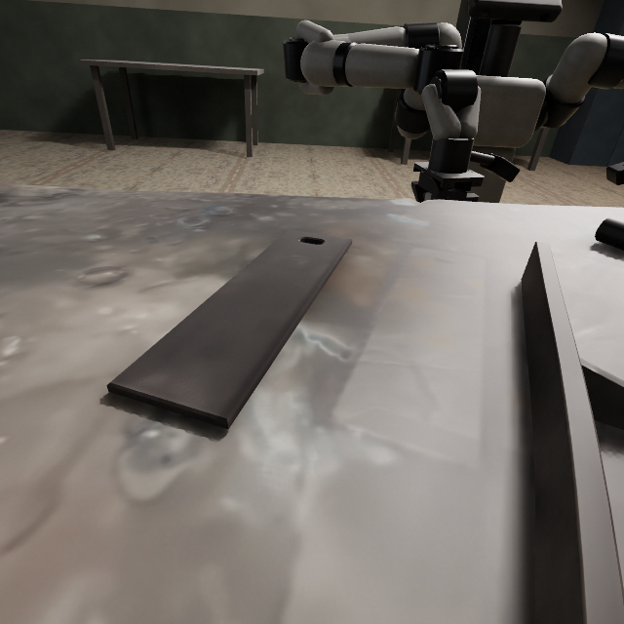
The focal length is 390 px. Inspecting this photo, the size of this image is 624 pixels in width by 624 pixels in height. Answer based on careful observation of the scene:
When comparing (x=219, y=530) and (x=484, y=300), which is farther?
(x=484, y=300)

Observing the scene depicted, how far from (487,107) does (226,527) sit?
0.956 m

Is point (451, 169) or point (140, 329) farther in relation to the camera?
point (451, 169)

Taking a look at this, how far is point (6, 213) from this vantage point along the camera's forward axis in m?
0.261

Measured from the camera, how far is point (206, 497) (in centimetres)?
10.0

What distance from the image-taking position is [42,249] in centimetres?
21.7

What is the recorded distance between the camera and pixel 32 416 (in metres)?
0.119

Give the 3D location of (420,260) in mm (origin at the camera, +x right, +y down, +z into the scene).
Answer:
(64, -30, 231)

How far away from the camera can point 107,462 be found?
10.7 cm

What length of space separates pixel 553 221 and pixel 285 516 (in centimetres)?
31.0

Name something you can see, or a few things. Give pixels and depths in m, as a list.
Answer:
- dark flat metal bar (238, 329): 0.154 m

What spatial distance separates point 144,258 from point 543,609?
0.696 feet

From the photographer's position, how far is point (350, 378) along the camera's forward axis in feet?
0.462

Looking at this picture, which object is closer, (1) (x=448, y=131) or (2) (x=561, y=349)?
(2) (x=561, y=349)

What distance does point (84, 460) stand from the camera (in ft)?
0.352

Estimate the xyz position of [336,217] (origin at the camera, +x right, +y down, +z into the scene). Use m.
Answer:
(0.018, -0.069, 0.287)

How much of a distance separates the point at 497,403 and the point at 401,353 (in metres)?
0.038

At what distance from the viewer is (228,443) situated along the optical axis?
115 mm
